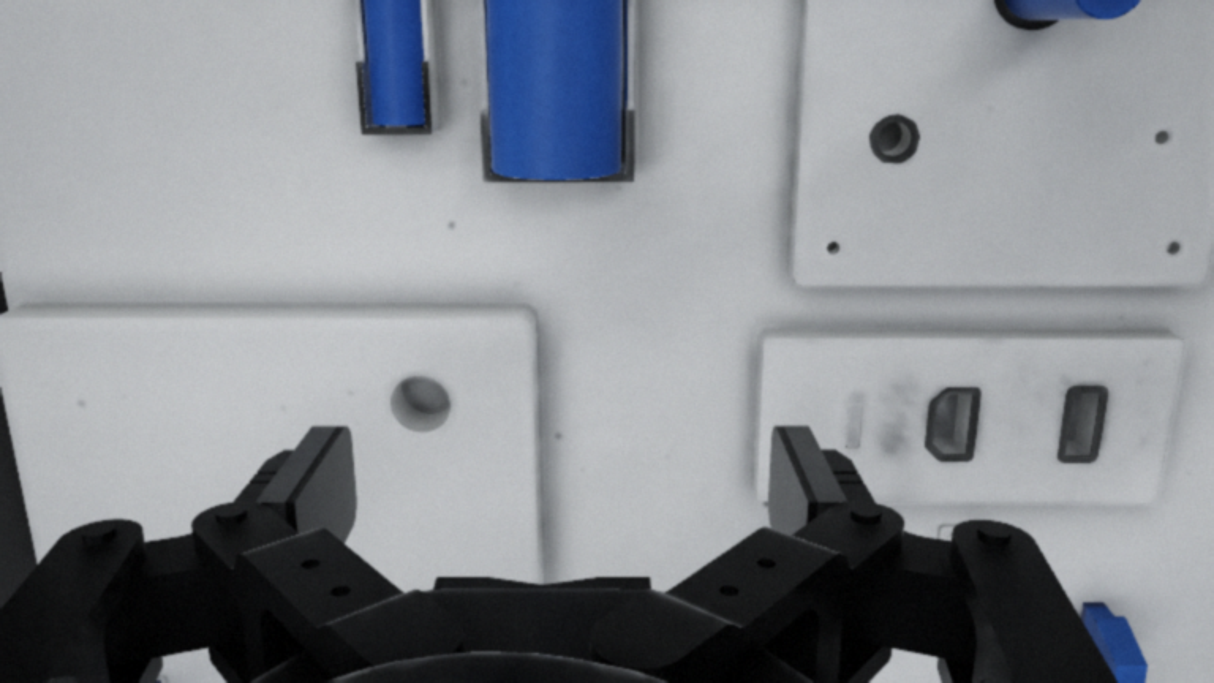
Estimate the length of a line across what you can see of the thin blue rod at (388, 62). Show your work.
Real span ~ 1.4 cm
Edge pixels: (368, 64), (423, 61)
Span in pixels = sqrt((423 - 368)**2 + (64 - 61)**2) = 55 px
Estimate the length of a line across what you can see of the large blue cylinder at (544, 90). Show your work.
Real span ~ 3.2 cm
Edge pixels: (490, 90), (622, 90)
Span in pixels = 622 - 490 = 132 px
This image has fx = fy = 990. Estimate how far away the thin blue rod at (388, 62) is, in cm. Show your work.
Distance = focal length * real span / span in pixels = 990 * 1.4 / 55 = 25.2 cm
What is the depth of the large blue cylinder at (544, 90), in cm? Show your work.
Distance = focal length * real span / span in pixels = 990 * 3.2 / 132 = 24.0 cm
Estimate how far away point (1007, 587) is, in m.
0.138
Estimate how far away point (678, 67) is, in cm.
26.3
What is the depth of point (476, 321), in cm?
27.1
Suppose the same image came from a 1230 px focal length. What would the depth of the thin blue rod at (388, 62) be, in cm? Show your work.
Distance = focal length * real span / span in pixels = 1230 * 1.4 / 55 = 31.3 cm
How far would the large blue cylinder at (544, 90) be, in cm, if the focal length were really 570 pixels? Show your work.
Distance = focal length * real span / span in pixels = 570 * 3.2 / 132 = 13.8 cm
